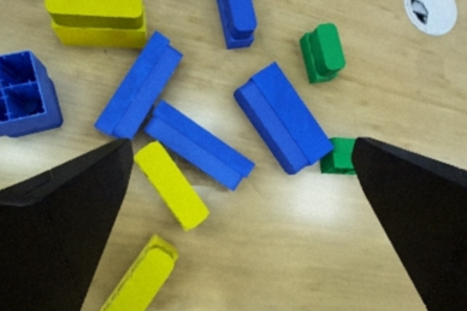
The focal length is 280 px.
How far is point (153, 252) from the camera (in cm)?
26.6
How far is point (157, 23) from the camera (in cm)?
35.4
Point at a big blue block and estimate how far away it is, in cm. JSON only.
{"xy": [294, 138], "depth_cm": 33.5}
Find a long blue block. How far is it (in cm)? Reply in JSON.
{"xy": [175, 128], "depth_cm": 31.1}
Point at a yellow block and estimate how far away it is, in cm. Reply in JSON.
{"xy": [141, 276], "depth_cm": 26.1}
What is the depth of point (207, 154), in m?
0.316
